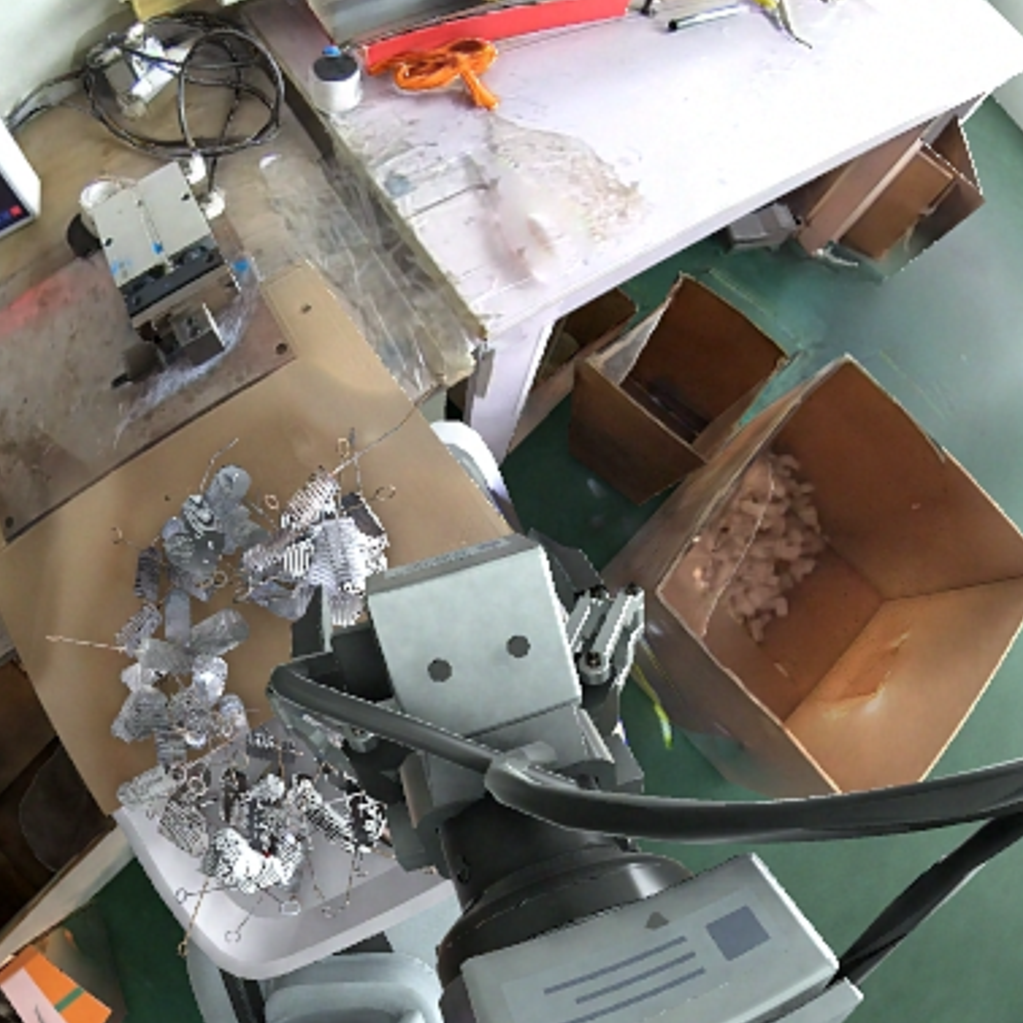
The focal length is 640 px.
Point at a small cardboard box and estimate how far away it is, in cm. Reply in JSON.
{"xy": [623, 426], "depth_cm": 99.9}
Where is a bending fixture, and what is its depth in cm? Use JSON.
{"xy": [152, 304], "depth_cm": 46.2}
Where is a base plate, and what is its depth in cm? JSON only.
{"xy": [52, 339], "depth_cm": 47.2}
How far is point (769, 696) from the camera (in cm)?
112.3
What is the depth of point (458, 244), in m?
0.547
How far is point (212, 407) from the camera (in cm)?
47.8
